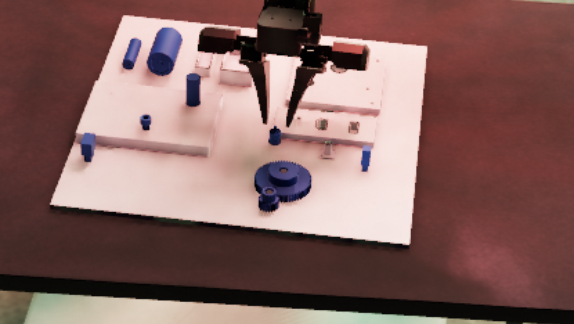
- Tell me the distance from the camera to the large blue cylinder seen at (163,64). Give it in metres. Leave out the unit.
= 1.78
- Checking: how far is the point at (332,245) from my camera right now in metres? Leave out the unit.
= 1.57
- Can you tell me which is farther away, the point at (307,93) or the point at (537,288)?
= point at (307,93)
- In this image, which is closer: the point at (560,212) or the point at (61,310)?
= point at (560,212)
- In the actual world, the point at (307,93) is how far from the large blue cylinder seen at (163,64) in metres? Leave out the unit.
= 0.18
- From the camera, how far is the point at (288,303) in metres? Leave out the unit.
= 1.53
